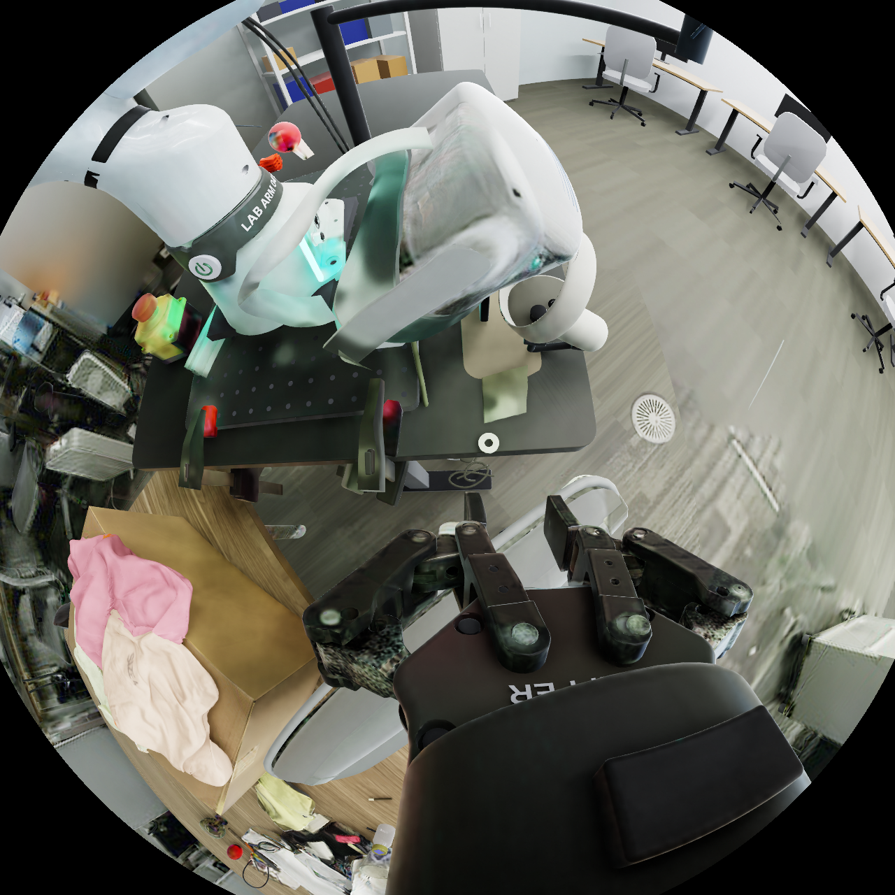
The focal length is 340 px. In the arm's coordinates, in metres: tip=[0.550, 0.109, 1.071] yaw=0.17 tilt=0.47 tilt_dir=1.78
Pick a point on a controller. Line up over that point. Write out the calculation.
Controller: pixel (535, 309)
Going straight down, the gripper lands at: (478, 523)
Offset right in the image ≈ 0.032 m
Offset up in the image ≈ 0.160 m
Image right, in the arm's axes = (cos(yaw), sin(yaw)) = (cos(0.17), sin(0.17)) = (0.986, 0.169)
Image up, in the arm's axes = (-sin(yaw), cos(yaw)) = (-0.169, 0.986)
Move = offset right × image right + offset up × image up = 0.032 × (0.986, 0.169) + 0.160 × (-0.169, 0.986) = (0.005, 0.163) m
Target = tip + move = (0.550, 0.109) + (0.005, 0.163) = (0.555, 0.272) m
Distance to move = √(0.005² + 0.163²) = 0.163 m
Lined up already (within 0.02 m)? 0.163 ≥ 0.02, so no
